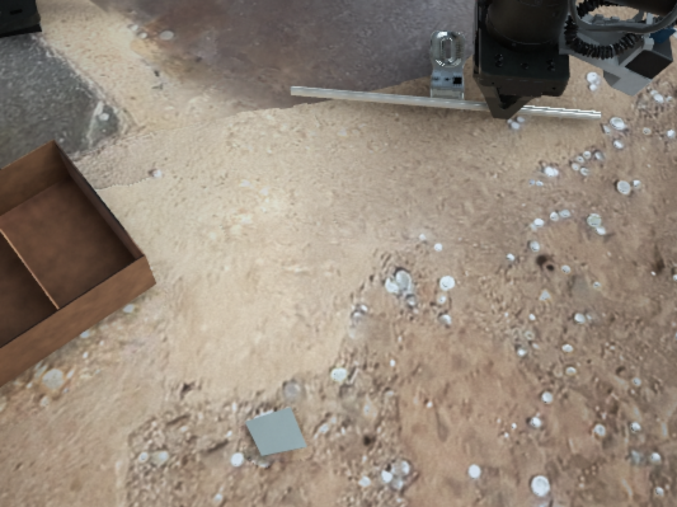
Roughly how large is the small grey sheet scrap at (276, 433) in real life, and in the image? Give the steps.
Real size ≈ 3.1 cm
Opposite edges: (254, 441), (298, 426)
Size in the image = sqrt((298 - 254)^2 + (441 - 426)^2) = 46 px
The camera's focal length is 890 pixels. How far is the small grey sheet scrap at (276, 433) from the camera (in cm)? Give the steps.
Depth = focal length * real size / size in the image = 890 * 3.1 / 46 = 60.0 cm
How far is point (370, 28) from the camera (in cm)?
81.0
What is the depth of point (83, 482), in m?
0.57
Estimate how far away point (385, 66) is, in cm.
78.7
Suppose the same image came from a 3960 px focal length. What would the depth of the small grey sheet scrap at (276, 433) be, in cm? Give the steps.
Depth = focal length * real size / size in the image = 3960 * 3.1 / 46 = 266.9 cm
